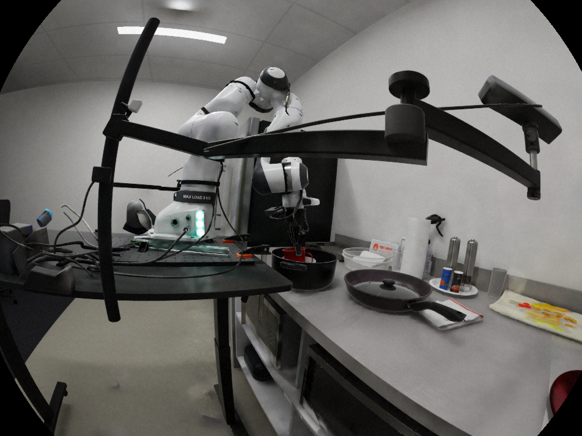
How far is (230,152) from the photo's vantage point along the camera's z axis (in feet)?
0.819

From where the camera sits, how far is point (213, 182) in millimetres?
625

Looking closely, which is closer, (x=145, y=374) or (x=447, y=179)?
(x=447, y=179)

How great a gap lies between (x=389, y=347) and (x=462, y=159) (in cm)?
93.9

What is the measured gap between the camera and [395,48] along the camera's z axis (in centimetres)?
111.8

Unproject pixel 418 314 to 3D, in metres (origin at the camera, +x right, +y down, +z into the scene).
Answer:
(0.376, 0.286, 0.540)

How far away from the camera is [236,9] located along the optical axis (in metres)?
1.219

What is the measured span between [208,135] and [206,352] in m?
1.629

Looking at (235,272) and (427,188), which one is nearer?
(235,272)

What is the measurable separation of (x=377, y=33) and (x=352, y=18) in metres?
0.253

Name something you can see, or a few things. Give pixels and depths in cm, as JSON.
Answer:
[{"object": "dark frying pan", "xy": [422, 290], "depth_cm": 66.8}, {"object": "white paper towel roll", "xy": [413, 242], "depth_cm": 84.4}, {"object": "patterned cloth", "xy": [521, 303], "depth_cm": 45.9}]

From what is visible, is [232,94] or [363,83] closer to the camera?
[232,94]

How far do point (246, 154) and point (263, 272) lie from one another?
0.374m

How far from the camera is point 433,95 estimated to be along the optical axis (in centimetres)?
93.2

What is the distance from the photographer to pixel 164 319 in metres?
1.787

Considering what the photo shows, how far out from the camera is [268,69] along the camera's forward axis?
2.249 ft

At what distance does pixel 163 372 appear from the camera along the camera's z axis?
1099 mm

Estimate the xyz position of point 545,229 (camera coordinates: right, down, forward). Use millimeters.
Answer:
(995, 40, 452)
